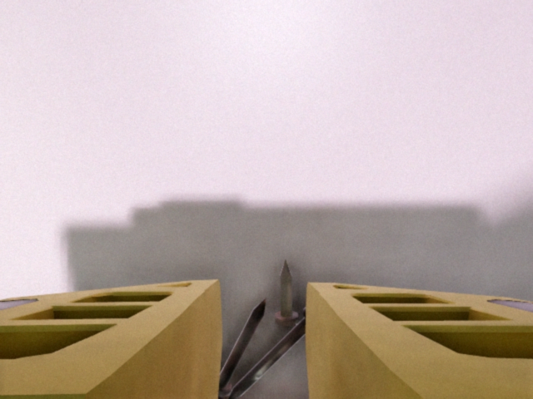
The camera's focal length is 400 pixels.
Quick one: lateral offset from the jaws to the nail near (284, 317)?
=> right: 0.2 inches
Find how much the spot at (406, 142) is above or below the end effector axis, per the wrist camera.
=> up: 1.3 inches
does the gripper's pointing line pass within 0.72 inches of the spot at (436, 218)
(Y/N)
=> N
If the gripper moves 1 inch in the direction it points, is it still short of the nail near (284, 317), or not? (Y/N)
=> N
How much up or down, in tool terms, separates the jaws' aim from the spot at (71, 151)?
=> up: 1.2 inches
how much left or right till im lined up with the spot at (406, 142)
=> right: 1.2 inches
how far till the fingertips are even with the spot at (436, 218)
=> 0.6 inches
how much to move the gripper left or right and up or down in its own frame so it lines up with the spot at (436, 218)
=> right: 1.6 inches; up: 0.6 inches
